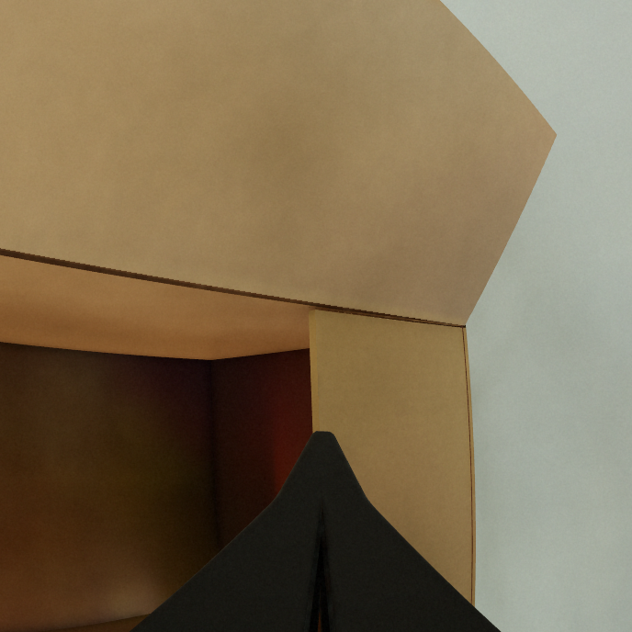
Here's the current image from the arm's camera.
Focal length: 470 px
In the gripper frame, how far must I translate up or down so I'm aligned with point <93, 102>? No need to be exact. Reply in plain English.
A correction of 3 inches up.
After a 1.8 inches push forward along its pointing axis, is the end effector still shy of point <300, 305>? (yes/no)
yes
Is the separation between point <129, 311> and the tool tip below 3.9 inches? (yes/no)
no
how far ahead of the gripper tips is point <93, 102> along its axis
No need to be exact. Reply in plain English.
2 inches along the approach axis.
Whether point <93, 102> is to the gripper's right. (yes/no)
no
